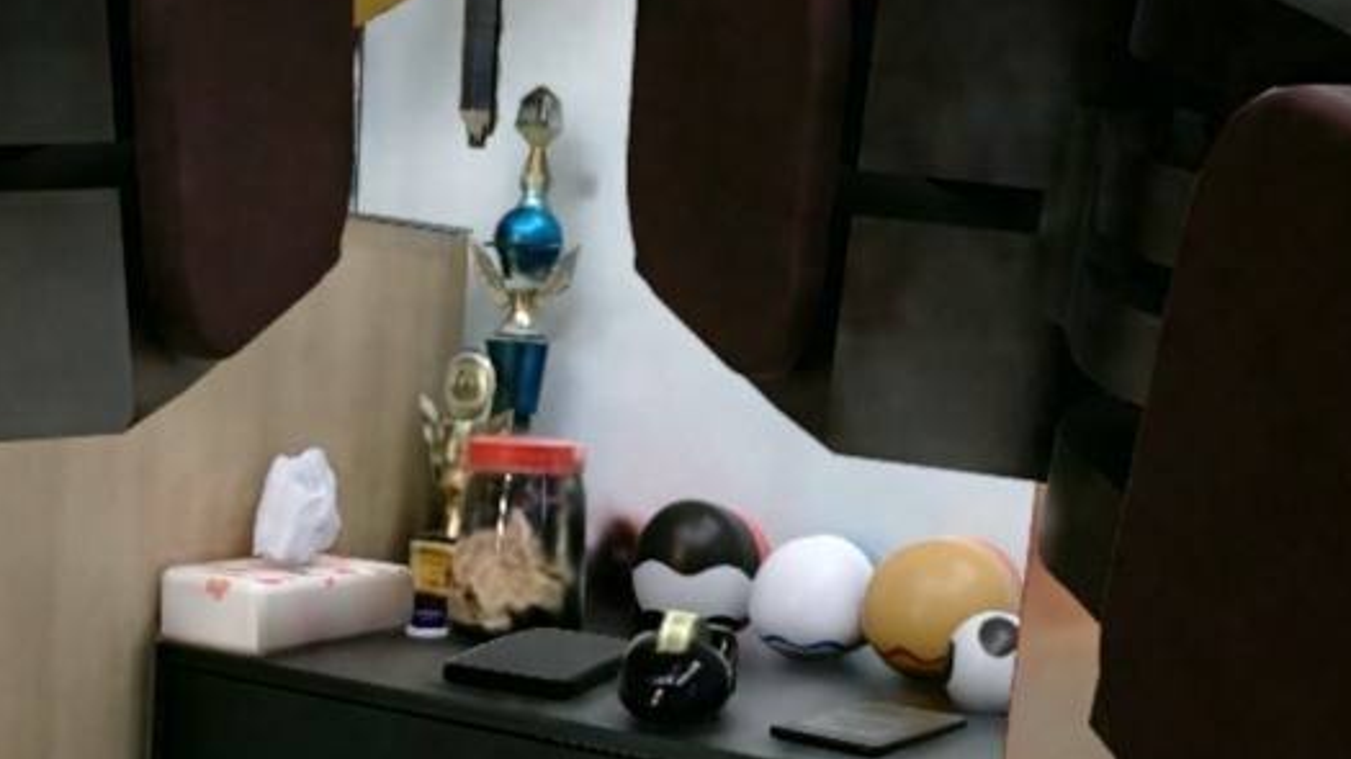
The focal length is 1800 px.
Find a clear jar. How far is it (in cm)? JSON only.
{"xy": [536, 502], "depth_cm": 143.6}
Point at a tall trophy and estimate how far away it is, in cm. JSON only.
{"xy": [515, 371], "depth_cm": 162.4}
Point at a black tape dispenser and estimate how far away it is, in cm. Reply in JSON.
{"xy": [657, 665], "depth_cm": 119.2}
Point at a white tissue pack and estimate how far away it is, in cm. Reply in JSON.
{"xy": [281, 618], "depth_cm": 133.6}
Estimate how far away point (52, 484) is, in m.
1.25
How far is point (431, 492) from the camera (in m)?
1.66
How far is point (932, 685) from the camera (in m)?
1.39
